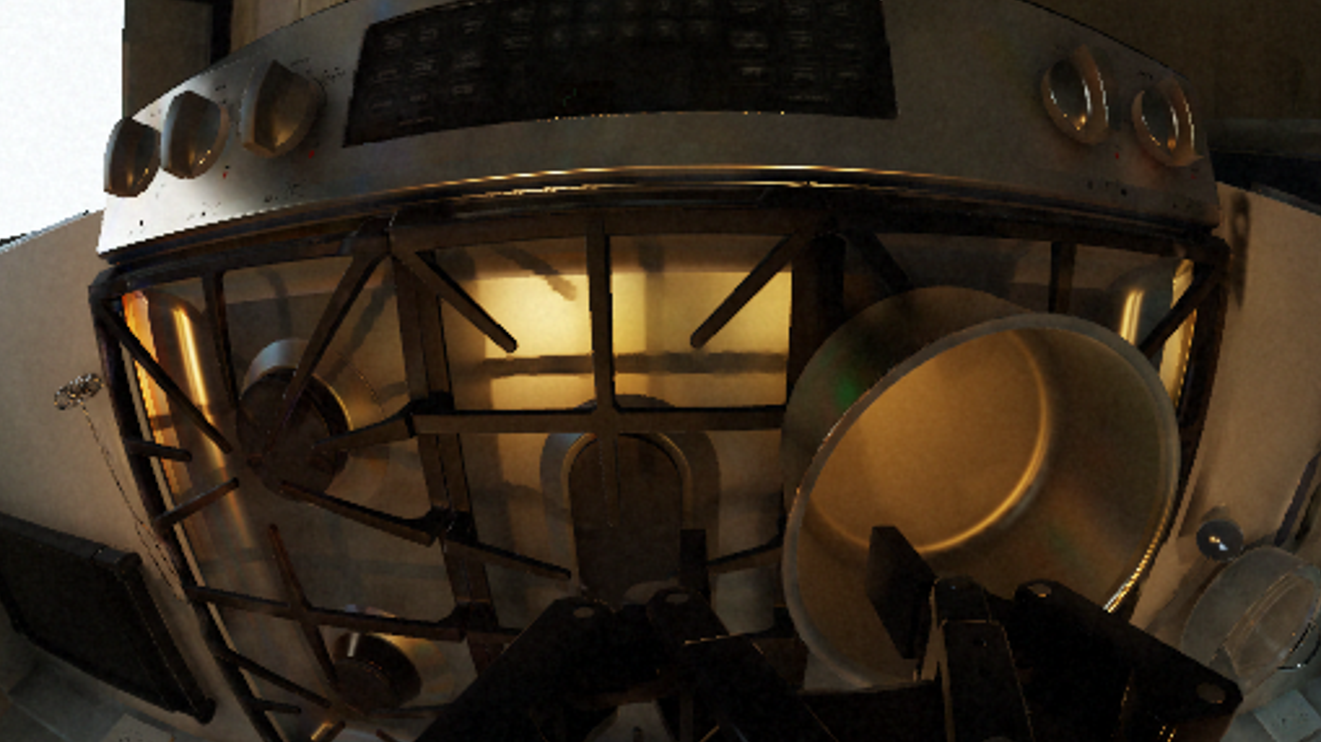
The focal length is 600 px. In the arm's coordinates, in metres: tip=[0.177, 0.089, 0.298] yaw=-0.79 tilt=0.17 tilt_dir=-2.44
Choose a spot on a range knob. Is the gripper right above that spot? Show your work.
Range knob: at (190, 154)
Spot straight below the gripper: (736, 353)
Gap right in the image ≈ -0.326 m
Gap up in the image ≈ 0.146 m
Image right, in the arm's axes = (cos(yaw), sin(yaw)) = (cos(-0.79), sin(-0.79)) = (0.704, -0.710)
Image up, in the arm's axes = (-sin(yaw), cos(yaw)) = (0.710, 0.704)
Move = gap right · image right + gap up · image up = -0.326 · (0.704, -0.710) + 0.146 · (0.710, 0.704) = (-0.126, 0.334) m
Target = tip + move = (0.177, 0.089) + (-0.126, 0.334) = (0.051, 0.423) m
Distance to move = √((-0.126)² + 0.334²) = 0.357 m
Lined up (within 0.02 m)? 0.357 ≥ 0.02, so no
